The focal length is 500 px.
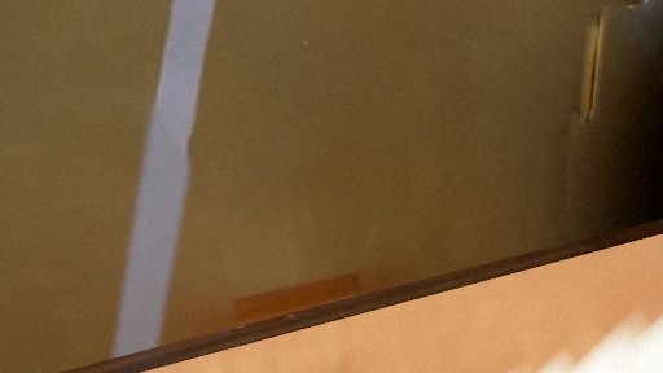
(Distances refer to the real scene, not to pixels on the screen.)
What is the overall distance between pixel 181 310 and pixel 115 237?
7.9 centimetres

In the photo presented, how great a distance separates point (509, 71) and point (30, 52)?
1.149ft

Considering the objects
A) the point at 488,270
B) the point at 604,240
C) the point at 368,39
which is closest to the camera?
the point at 368,39

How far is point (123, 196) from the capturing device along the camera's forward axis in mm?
355

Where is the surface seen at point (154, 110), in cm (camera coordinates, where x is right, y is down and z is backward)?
(-12.2, -5.2, -34.3)

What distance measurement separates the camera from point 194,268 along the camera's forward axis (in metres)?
0.39

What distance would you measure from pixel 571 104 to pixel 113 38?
0.37 metres

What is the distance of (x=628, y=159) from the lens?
480 millimetres

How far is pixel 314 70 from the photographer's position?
0.37 metres

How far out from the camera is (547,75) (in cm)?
42.4

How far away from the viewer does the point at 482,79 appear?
408 millimetres

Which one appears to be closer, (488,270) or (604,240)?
(488,270)

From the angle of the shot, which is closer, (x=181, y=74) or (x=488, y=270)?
(x=181, y=74)

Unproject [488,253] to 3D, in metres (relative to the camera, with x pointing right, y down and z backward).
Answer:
(0.147, 0.062, -0.467)

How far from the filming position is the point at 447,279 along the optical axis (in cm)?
45.1

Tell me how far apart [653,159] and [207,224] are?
0.43 meters

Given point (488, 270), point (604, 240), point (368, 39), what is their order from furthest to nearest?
point (604, 240), point (488, 270), point (368, 39)

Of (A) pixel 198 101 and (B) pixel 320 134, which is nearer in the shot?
(A) pixel 198 101

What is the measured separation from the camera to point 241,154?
370 mm

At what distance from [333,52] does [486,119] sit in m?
0.15

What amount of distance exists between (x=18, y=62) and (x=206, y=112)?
0.384ft

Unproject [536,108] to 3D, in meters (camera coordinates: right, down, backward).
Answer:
(0.178, -0.068, -0.432)

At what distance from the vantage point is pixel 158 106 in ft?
1.12
